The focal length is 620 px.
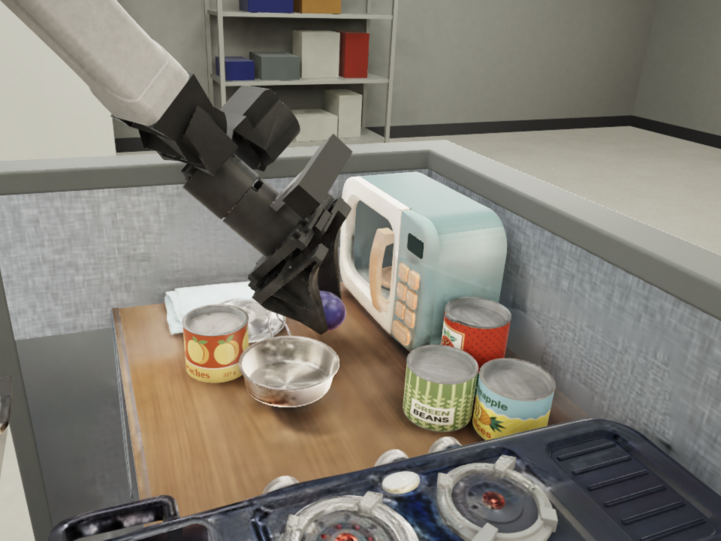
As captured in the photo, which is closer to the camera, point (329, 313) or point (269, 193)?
point (269, 193)

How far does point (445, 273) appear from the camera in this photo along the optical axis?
2.017 ft

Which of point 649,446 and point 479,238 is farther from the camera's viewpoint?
point 479,238

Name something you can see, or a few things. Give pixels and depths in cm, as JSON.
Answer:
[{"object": "silver metal saucepan", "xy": [282, 368], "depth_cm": 63.2}]

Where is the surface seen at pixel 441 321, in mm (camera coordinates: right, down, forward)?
(82, 52, 637)

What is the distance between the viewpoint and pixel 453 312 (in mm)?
619

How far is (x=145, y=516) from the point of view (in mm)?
400

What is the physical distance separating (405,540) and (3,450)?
1.271 ft

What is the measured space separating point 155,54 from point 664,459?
489 millimetres

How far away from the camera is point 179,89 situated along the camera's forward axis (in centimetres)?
49.3

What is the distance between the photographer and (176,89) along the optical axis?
491 millimetres

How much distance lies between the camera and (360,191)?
72.7cm

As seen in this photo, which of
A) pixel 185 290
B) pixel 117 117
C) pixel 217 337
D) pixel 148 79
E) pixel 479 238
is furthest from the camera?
pixel 185 290

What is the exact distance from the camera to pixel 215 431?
1.762ft

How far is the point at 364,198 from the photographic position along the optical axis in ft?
2.354

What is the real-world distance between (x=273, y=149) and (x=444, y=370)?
10.37 inches

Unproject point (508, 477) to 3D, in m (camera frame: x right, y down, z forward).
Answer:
(0.103, 0.145, 0.441)

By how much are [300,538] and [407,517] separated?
72 millimetres
